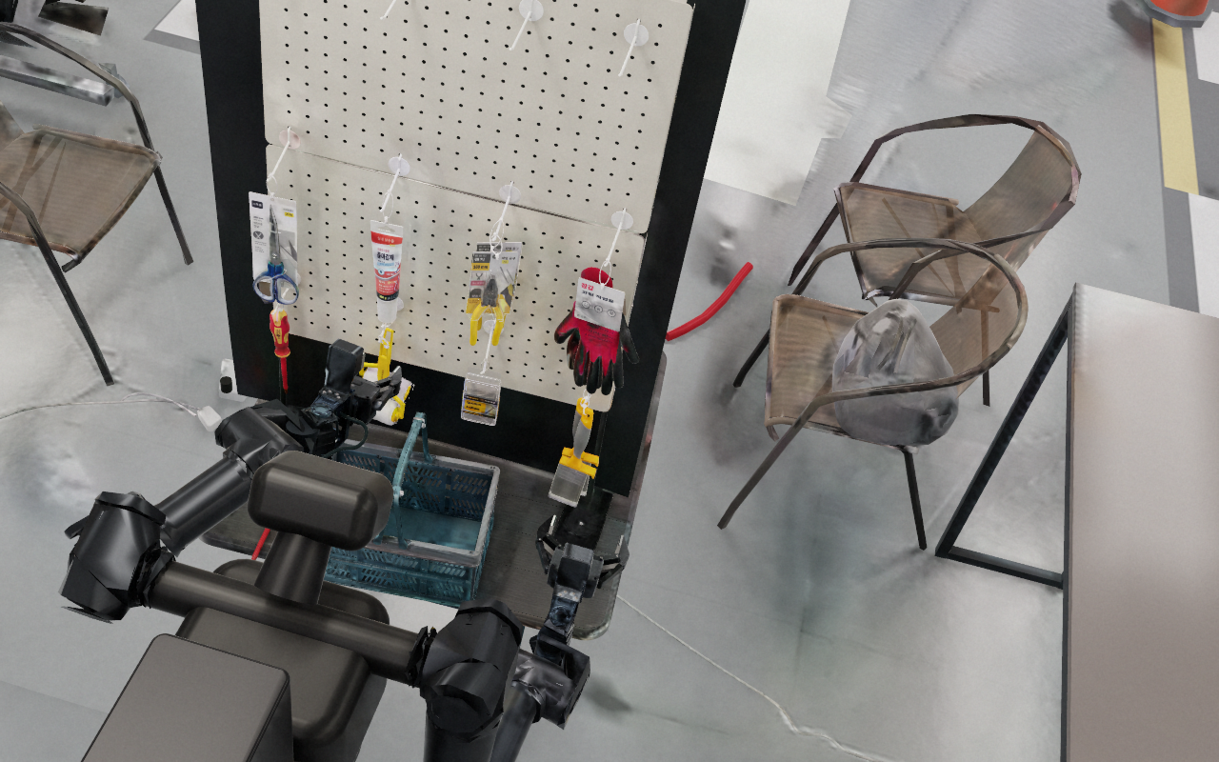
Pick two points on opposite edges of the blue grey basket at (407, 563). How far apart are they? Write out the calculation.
Real size ≈ 30.9 cm
Opposite edges: (392, 594), (426, 418)
Size in the image = √((426 − 392)² + (594 − 418)²) = 179 px
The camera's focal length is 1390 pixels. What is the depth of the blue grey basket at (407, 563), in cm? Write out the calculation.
Distance from the camera = focal length × real size / size in the image = 1390 × 30.9 / 179 = 239.9 cm
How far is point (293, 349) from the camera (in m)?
2.529
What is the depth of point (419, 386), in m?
2.538
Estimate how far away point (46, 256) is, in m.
3.253
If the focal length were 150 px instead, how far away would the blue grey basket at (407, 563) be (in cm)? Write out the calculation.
Distance from the camera = focal length × real size / size in the image = 150 × 30.9 / 179 = 25.9 cm
